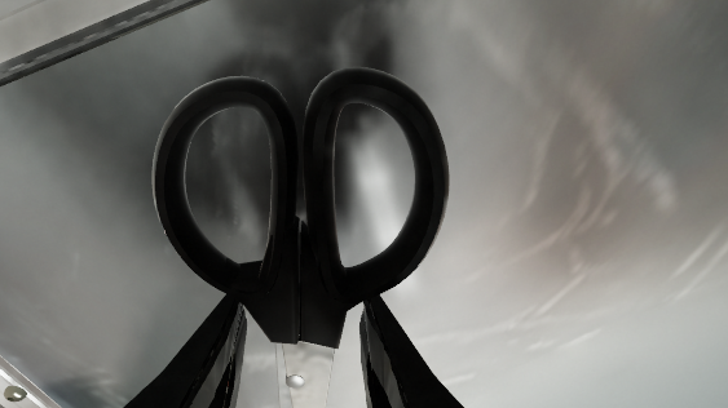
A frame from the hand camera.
Prompt: Relative to the gripper, how far over to the left or right is point (128, 282)? Use a full sentence.
Response: The off-center distance of point (128, 282) from the gripper centerline is 7.4 centimetres to the left.

Prompt: Would the tool's pointing direction hit within 5 centimetres of point (526, 4)?
Response: no

Prompt: By how much should the gripper move forward to bring its tips level with point (128, 282)? Use a full sentence.
Response: In the pointing direction, the distance still to close between the jaws and point (128, 282) is 2.9 centimetres.

Prompt: For this image, determine the depth of point (526, 4). Use a full sentence.
Response: The image puts point (526, 4) at a depth of 8.7 centimetres.

